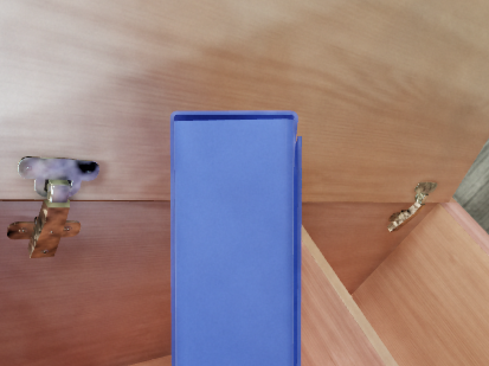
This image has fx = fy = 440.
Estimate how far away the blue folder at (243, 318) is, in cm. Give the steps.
Actual size ≈ 3.9 cm
Opposite edges: (171, 318), (300, 318)
Size in the image = 300 - 171 = 129 px
Distance from the camera = focal length × actual size / size in the image = 440 × 3.9 / 129 = 13.3 cm
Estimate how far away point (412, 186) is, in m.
0.73
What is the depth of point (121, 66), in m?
0.35
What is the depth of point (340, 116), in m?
0.53
